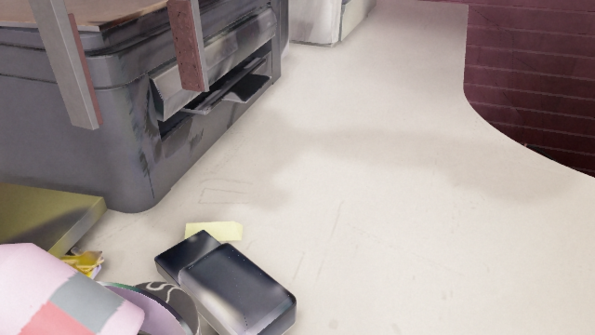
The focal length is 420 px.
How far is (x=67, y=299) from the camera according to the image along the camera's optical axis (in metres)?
0.15

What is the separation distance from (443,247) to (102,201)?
28.5 centimetres

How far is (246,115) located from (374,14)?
58.5 centimetres

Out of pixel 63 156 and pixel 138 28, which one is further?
pixel 63 156

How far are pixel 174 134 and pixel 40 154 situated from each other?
0.11 meters

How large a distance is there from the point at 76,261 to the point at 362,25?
0.76 m

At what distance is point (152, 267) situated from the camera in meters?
0.32

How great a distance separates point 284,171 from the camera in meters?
0.43

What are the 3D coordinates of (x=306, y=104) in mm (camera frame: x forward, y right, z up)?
(563, 12, 85)

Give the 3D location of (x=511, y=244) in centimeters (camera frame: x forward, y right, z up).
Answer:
(34.2, 17.6, -6.3)

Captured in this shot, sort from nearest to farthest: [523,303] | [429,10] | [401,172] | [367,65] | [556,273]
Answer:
[523,303] → [556,273] → [401,172] → [367,65] → [429,10]

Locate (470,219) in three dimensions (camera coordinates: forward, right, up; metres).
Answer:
(0.368, 0.153, -0.046)

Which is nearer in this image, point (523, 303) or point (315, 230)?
point (523, 303)

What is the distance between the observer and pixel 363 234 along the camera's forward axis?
35.0cm

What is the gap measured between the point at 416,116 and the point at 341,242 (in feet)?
0.84

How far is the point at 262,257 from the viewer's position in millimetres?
328

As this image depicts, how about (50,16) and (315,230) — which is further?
(315,230)

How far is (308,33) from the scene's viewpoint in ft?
2.49

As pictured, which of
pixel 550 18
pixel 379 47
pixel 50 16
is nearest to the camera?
pixel 50 16

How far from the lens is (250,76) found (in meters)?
0.49

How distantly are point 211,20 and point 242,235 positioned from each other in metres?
0.21

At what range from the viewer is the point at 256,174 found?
42.4cm

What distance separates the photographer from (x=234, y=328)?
0.25 meters
